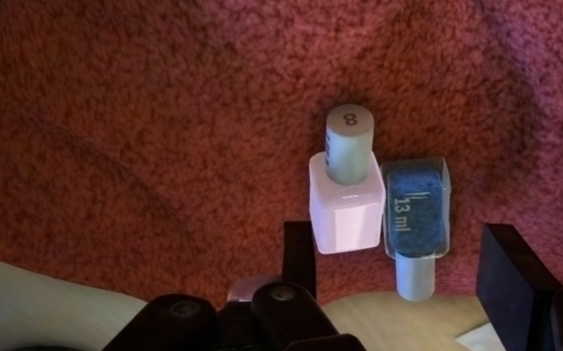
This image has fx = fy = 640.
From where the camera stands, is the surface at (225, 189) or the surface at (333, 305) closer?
surface at (225, 189)
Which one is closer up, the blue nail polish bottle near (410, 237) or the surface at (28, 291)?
blue nail polish bottle near (410, 237)
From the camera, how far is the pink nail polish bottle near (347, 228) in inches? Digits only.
10.3
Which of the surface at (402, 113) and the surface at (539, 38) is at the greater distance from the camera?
surface at (402, 113)
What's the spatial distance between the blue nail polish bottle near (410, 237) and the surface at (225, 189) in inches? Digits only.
3.2
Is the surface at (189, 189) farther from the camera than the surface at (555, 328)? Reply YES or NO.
YES
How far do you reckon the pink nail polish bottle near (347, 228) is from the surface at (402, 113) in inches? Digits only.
2.0
